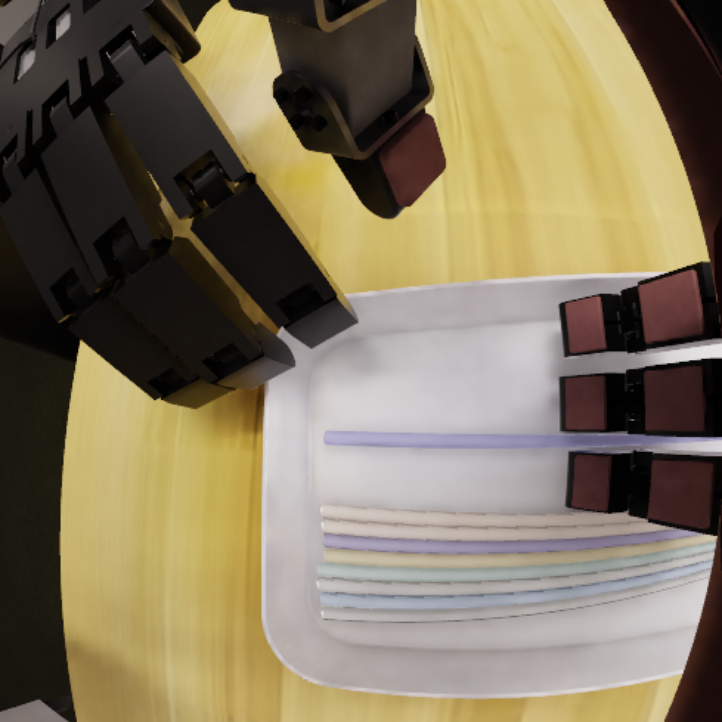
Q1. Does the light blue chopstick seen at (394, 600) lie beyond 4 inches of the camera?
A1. yep

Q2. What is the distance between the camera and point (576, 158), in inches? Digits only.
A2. 9.3

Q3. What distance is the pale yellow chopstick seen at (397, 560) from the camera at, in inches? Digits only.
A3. 7.6

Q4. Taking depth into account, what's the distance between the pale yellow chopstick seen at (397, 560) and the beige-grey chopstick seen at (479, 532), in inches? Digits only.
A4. 1.7

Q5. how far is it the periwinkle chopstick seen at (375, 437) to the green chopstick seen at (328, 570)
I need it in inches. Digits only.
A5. 3.0

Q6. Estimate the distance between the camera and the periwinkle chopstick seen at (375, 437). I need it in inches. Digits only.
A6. 8.4

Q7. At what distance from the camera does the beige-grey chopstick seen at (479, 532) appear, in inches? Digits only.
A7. 7.4

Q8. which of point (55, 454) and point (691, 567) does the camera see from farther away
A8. point (55, 454)

